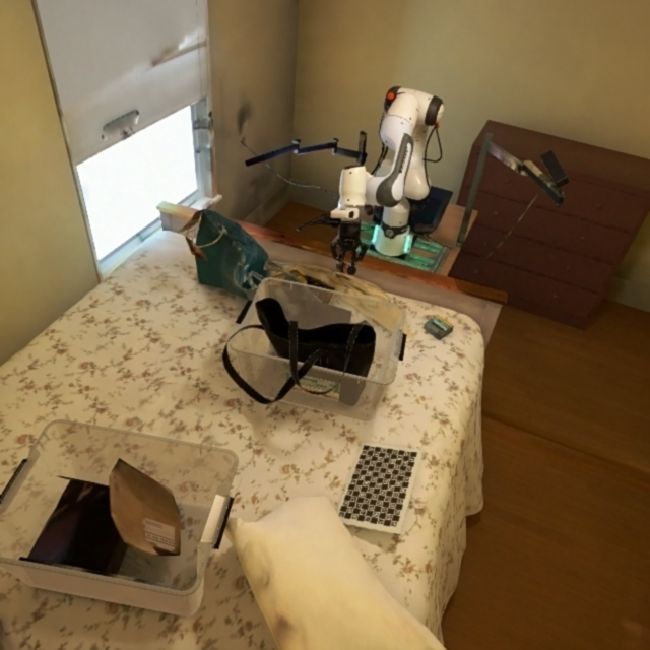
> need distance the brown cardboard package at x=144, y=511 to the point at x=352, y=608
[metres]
0.60
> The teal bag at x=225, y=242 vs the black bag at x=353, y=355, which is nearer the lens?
black bag
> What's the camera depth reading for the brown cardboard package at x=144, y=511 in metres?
1.48
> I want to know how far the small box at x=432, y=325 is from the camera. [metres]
2.25
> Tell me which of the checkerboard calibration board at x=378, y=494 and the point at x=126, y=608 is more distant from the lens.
checkerboard calibration board at x=378, y=494
